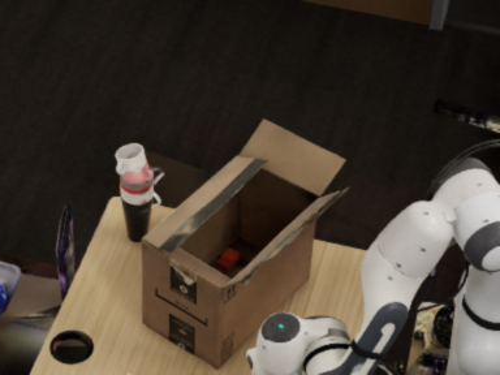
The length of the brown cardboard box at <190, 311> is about 0.5 m.
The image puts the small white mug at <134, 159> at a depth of 3.6 m.
